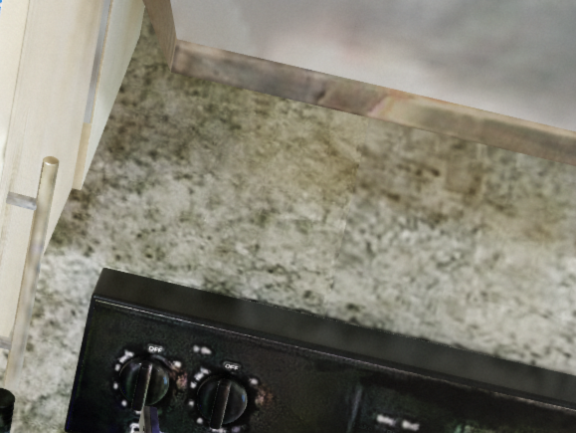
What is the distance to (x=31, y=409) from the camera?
136.13 inches

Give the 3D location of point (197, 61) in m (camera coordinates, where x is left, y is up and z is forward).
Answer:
(0.070, 0.120, 2.718)

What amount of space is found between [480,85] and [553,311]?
0.631 m

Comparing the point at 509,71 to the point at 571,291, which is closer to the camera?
the point at 509,71

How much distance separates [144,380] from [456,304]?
303 millimetres

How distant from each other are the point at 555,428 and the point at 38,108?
846 millimetres

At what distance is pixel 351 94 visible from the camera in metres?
2.713

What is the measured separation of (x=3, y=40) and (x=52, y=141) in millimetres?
323

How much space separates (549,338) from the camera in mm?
3325

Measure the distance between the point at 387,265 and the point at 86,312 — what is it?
0.302m

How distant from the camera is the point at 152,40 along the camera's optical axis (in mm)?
3219

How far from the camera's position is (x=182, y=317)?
129.65 inches

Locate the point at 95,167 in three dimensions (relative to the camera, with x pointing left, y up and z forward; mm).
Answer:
(181, 46, 3300)

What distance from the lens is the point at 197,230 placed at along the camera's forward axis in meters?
3.320

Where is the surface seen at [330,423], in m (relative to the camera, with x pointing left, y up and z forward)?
(-0.040, -0.195, 3.309)

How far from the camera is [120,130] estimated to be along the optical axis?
10.744ft

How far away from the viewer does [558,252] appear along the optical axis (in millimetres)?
3273

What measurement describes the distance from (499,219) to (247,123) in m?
0.251

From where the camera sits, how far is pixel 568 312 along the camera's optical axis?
130.16 inches

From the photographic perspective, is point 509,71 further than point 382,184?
No
